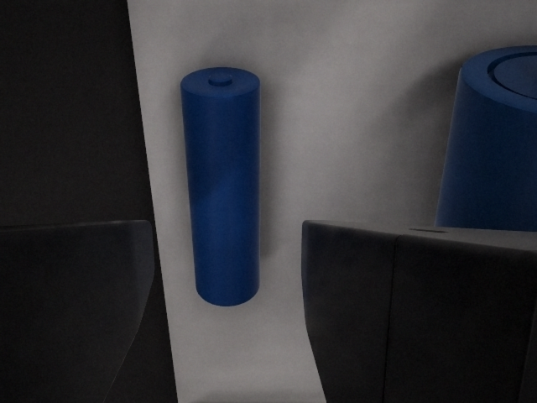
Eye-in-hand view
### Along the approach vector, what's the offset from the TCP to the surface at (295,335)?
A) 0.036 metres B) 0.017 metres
A

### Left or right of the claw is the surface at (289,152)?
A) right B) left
A

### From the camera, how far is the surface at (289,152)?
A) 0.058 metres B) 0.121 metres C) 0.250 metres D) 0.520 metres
B

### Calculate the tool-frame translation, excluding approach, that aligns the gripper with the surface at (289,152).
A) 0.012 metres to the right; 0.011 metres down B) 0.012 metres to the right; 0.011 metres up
B

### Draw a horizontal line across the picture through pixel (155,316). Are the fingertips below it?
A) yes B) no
B

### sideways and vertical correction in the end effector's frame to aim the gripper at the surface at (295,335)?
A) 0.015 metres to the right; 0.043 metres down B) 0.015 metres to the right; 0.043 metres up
A

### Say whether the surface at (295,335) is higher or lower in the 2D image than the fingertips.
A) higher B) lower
B

